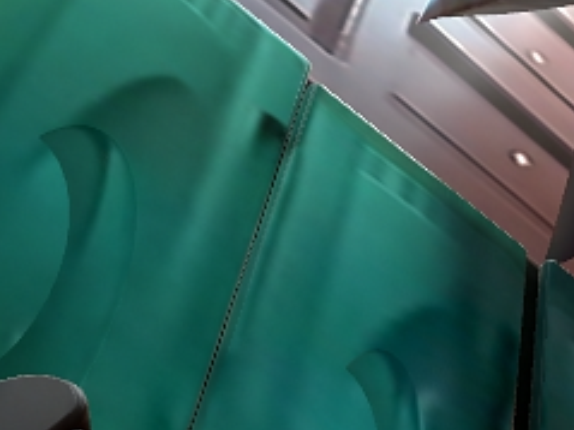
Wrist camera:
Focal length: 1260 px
### Is the distance from the camera to point (214,414) smaller than the distance from the camera to point (253,159)?
yes

### What's the distance to point (164,140) from the camera position (centimeters)? No need to be exact. Tell me briefly.
Approximately 68 centimeters.

### For this image, determine the depth of point (438,63). In centimeters, please. No need to be exact. Tell me briefly.
Depth: 142 centimeters.

### What's the length of the vector from point (390,51) to point (253,159) (centimeters)? No need to be exact. Answer in a sentence.
The distance is about 68 centimeters.

### Depth of point (313,212) from the viewer (centimeters)? No need to be exact. Tell me briefly.
Roughly 73 centimeters from the viewpoint.

### Roughly how far is point (438,63) from point (164,140) in the actual scene (centimeters)? No need to be exact. Answer in a sentence.
That's roughly 79 centimeters.

### At what distance from the camera does point (390,51) appear (centimeters)? No need to be exact. Tell me briefly.
Roughly 137 centimeters from the viewpoint.

### How far back from the lens is point (455,171) (centimeters)? No need to be exact. Tell me briefly.
Around 134 centimeters.

